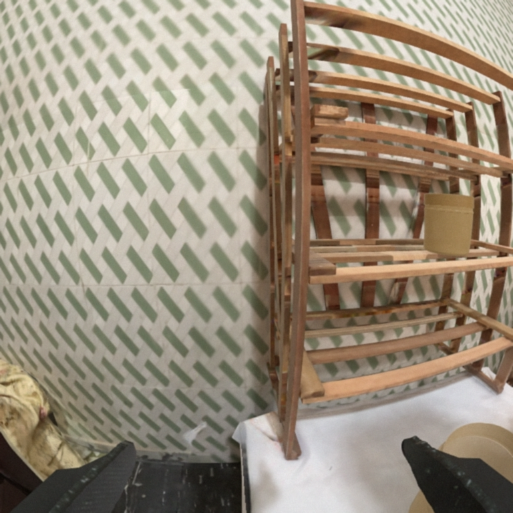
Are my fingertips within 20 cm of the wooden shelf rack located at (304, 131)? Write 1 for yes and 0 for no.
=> 0
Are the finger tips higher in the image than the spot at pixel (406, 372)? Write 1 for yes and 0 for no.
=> 0
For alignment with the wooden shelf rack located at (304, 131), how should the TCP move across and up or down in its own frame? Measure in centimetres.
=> 4.7 cm right; 22.2 cm up
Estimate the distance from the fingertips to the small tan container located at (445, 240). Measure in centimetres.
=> 44.9 cm
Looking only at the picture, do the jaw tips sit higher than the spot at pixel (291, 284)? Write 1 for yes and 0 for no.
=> 0
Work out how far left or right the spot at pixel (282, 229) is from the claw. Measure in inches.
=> 1.4 in right
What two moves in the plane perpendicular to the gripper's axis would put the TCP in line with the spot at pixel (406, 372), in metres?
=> 0.239 m right; 0.093 m down
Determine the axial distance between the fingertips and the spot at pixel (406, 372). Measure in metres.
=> 0.275 m
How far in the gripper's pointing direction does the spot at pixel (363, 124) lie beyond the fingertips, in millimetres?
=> 156 mm
